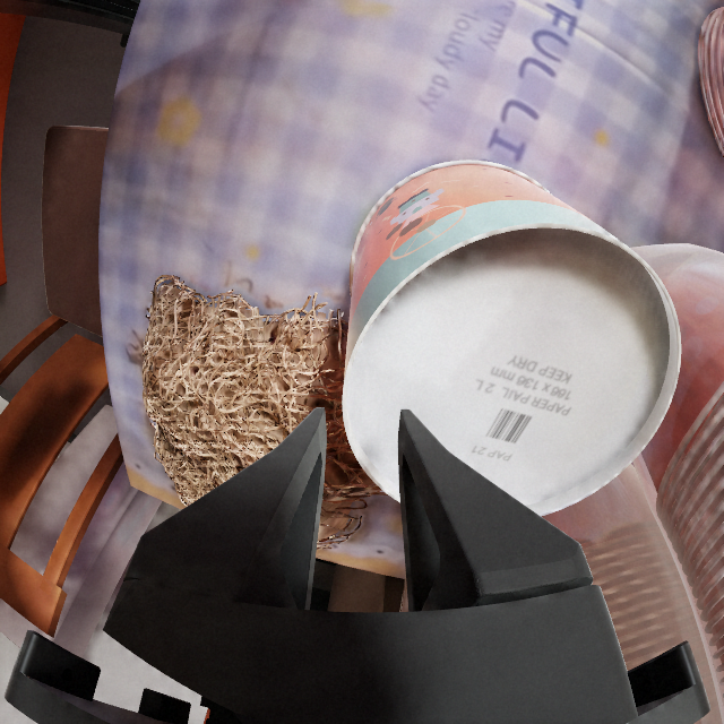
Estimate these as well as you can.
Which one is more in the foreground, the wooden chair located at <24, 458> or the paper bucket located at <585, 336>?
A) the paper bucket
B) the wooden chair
A
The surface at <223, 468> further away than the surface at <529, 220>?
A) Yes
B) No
A
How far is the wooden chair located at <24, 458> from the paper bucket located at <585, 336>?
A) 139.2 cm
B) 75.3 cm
B
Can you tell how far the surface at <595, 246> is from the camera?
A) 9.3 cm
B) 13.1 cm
A
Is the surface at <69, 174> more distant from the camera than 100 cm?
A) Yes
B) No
B
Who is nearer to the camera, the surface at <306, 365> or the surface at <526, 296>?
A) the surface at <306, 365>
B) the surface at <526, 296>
B
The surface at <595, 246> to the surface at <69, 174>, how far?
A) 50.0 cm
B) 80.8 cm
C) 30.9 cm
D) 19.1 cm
B
